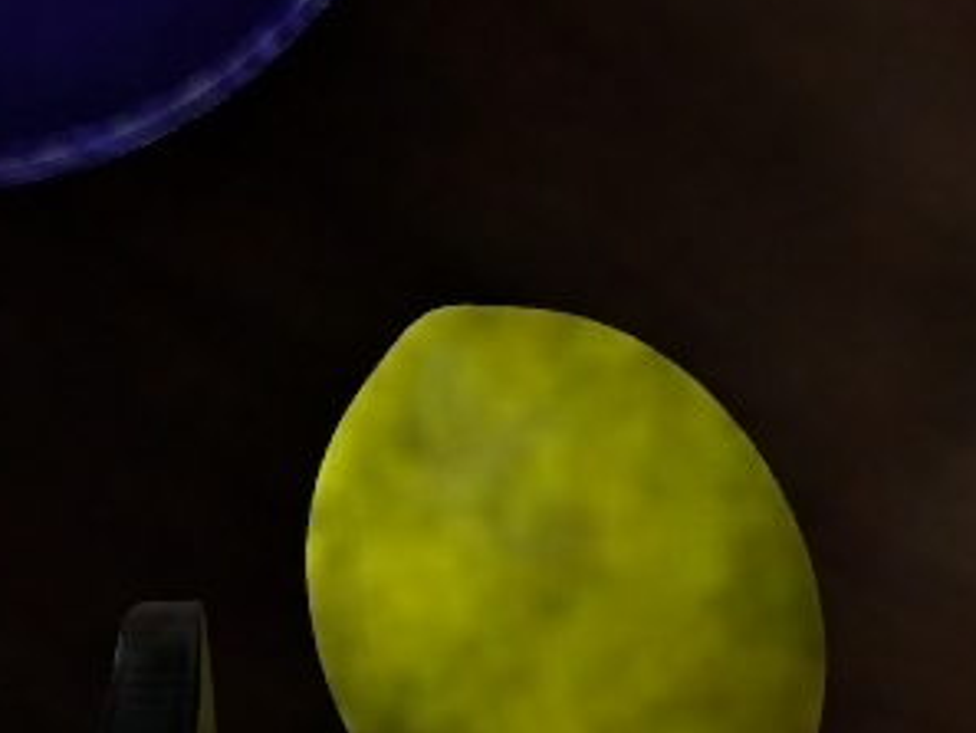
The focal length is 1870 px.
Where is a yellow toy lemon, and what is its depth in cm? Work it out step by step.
Pixel: (471, 596)
Opposite edges: (312, 611), (821, 611)
Apparent span = 821 - 312 = 509 px
Physical span ≈ 4.5 cm
Distance = focal length · physical span / apparent span = 1870 · 4.5 / 509 = 16.5 cm
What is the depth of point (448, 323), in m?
0.17
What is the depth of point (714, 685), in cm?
15.6
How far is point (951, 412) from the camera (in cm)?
19.6
